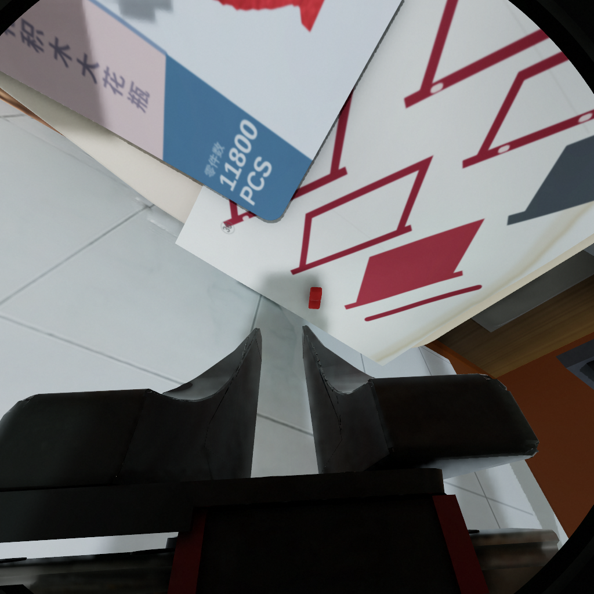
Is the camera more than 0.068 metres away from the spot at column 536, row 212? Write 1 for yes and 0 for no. 1
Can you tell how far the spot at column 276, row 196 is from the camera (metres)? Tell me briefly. The depth is 0.143 metres.
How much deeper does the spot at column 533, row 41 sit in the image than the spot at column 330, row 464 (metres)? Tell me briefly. About 0.026 metres.
